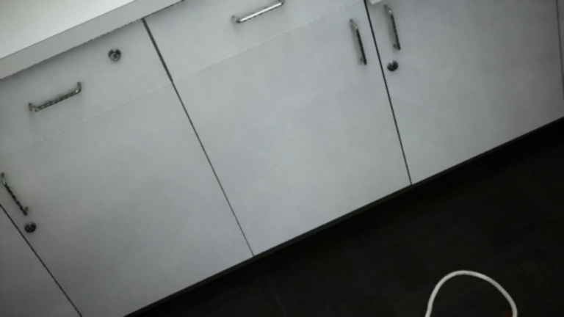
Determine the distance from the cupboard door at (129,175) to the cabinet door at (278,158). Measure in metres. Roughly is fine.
Around 0.3 meters.
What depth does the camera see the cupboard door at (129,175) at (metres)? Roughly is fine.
1.8 meters from the camera.
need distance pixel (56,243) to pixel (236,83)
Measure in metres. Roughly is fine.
Best guess: 0.5 meters.
